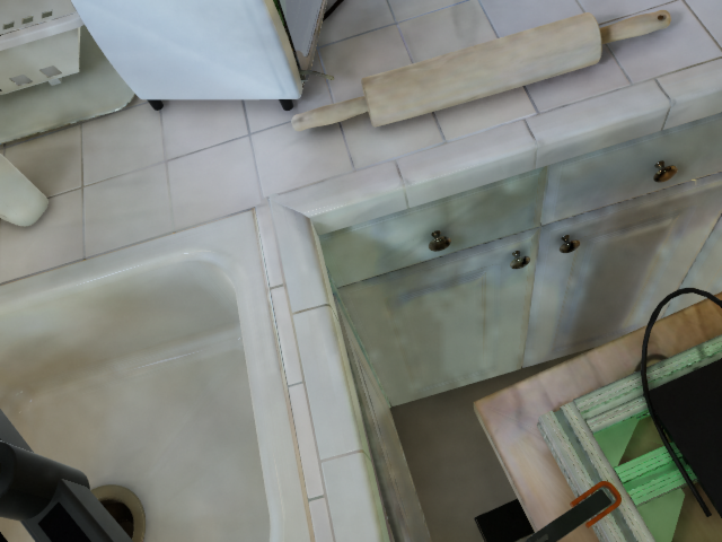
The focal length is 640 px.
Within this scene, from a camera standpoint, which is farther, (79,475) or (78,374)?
(78,374)

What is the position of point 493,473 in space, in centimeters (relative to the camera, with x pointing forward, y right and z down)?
(143.2, 29.8, 45.5)

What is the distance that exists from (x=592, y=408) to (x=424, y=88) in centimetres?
38.9

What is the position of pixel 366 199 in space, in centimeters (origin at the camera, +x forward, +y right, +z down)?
(72.9, 0.6, -8.2)

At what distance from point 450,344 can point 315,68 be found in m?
0.587

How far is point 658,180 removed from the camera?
82.6 centimetres

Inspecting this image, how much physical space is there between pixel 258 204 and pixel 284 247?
0.071 metres

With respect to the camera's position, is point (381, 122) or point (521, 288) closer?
point (381, 122)

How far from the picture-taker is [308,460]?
0.597 meters

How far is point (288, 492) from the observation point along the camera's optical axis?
0.585 m

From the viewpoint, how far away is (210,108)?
83.5 centimetres

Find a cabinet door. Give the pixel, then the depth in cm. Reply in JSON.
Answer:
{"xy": [436, 308], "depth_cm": 104.6}

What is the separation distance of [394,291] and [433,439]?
0.654 m

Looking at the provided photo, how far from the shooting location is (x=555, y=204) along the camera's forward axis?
858mm

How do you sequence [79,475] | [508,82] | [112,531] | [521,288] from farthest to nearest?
[521,288] → [508,82] → [79,475] → [112,531]

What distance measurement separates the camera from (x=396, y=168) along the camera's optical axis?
0.737m

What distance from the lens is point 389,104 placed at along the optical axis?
728 mm

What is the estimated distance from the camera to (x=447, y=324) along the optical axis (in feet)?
3.649

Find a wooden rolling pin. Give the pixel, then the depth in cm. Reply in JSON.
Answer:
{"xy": [382, 95], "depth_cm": 72.4}
